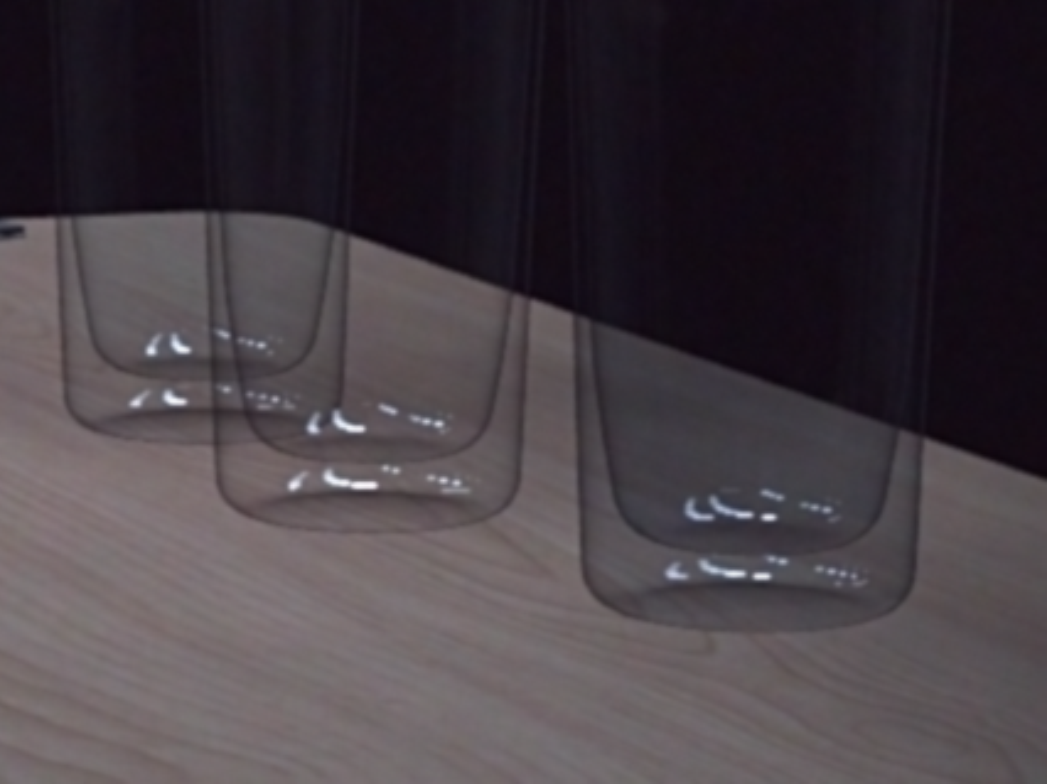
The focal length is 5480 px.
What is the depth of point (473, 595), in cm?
91.4
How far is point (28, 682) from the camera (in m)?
0.846
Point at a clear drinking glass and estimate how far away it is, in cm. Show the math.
Pixel: (374, 305)
Endpoints: (204, 211), (533, 211)
Apparent size = 533 − 204 = 329 px
Actual size ≈ 5.8 cm
Depth = focal length × actual size ÷ apparent size = 5480 × 5.8 ÷ 329 = 96.6 cm
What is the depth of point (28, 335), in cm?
120.0
